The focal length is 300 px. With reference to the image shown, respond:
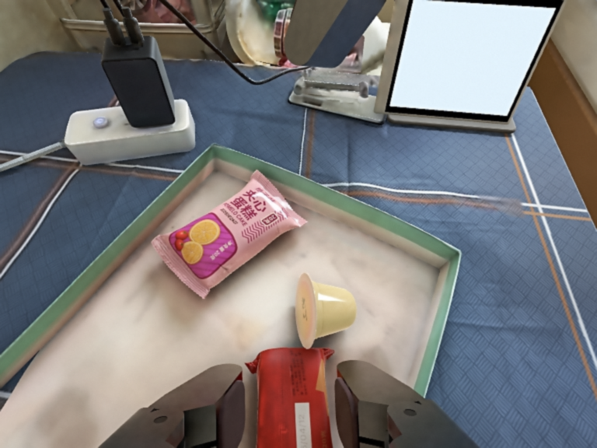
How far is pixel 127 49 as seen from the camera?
24.6 centimetres

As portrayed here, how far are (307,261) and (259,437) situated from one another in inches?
4.84

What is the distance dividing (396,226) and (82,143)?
0.974 feet

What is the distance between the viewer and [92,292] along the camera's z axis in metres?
0.23

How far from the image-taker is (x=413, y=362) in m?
0.21

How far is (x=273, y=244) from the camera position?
25.7 centimetres

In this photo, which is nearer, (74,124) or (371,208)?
(371,208)

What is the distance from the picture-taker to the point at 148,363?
0.21m

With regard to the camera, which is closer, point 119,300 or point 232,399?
point 232,399

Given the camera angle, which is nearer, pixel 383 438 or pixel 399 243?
pixel 383 438

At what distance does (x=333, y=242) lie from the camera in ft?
0.85

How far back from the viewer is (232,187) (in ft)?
0.95

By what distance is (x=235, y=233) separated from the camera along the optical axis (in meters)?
0.23

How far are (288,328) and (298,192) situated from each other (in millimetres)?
117

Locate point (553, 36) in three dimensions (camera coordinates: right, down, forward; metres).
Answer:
(1.098, -0.804, 1.292)

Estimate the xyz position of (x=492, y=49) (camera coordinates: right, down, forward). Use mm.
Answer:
(189, -170, 293)

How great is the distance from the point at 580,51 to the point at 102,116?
5.282ft
